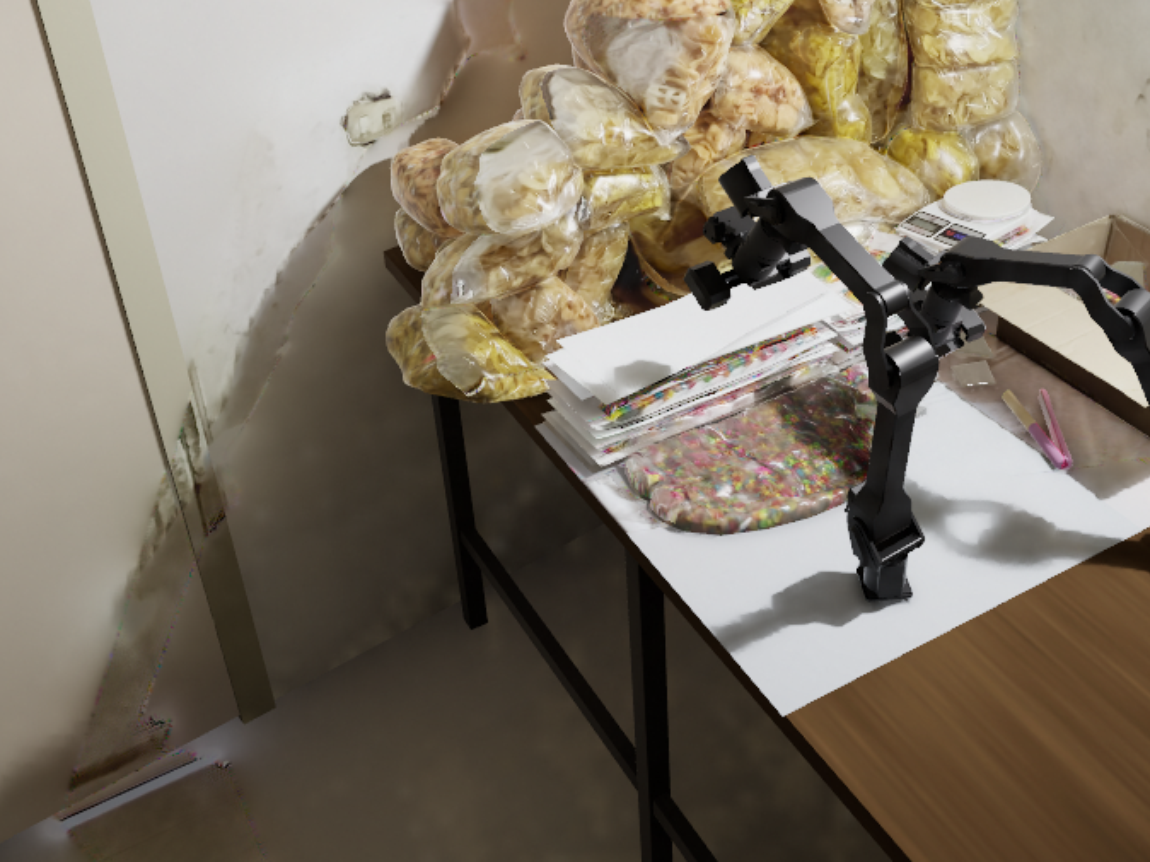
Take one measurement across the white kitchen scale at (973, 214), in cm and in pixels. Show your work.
Physical size: about 23.0 cm
Edges: (899, 224), (1030, 204)
Size in the image = sqrt((1030 - 899)^2 + (224 - 204)^2) = 133 px
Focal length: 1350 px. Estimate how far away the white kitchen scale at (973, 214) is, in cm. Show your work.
Distance = focal length * physical size / size in the image = 1350 * 23.0 / 133 = 233.5 cm
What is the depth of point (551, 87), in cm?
234.9
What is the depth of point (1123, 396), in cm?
214.8
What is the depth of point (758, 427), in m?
2.122
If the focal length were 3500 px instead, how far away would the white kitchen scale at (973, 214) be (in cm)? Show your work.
Distance = focal length * physical size / size in the image = 3500 * 23.0 / 133 = 605.3 cm
